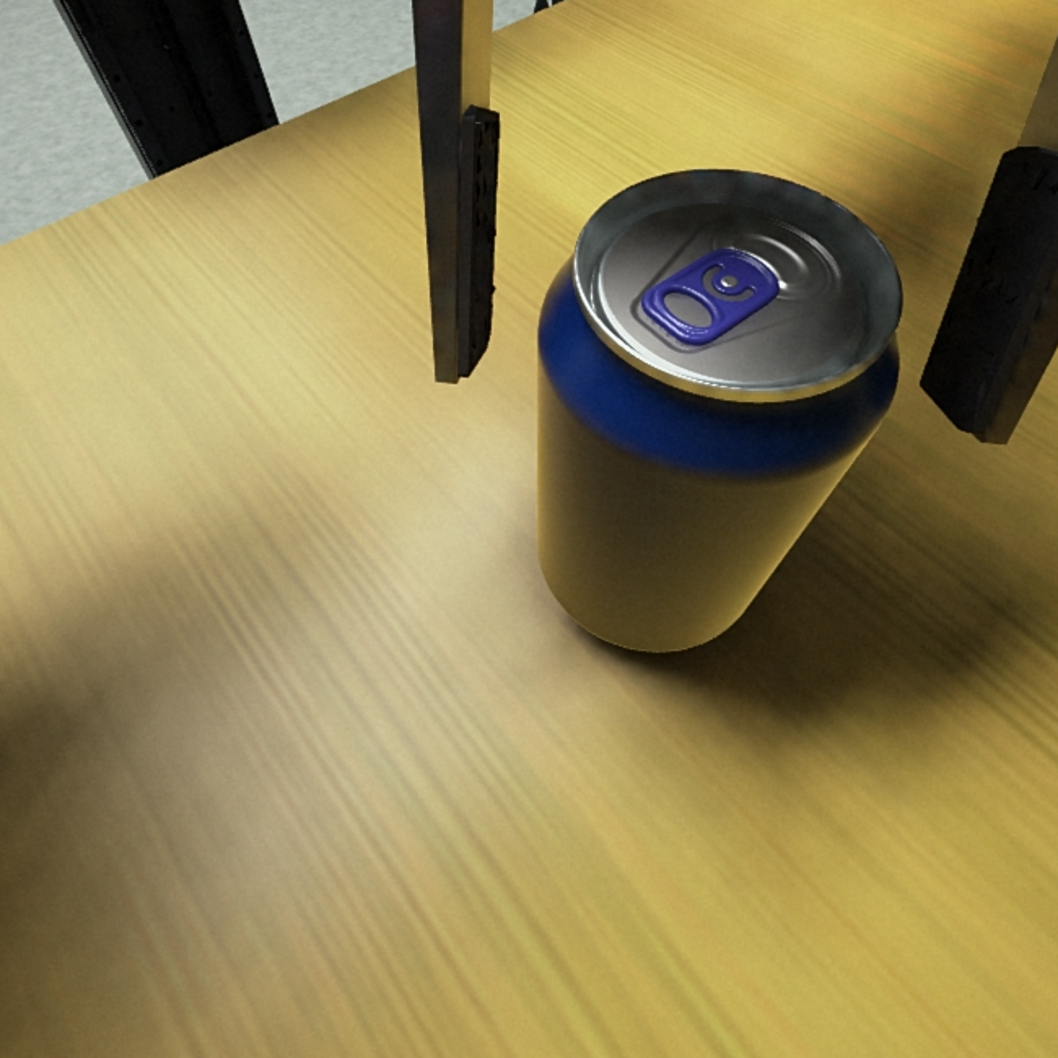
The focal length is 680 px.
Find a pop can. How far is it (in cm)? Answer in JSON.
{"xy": [788, 314], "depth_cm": 11.5}
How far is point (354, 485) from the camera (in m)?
0.228
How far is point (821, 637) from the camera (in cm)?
19.9
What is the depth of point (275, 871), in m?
0.168
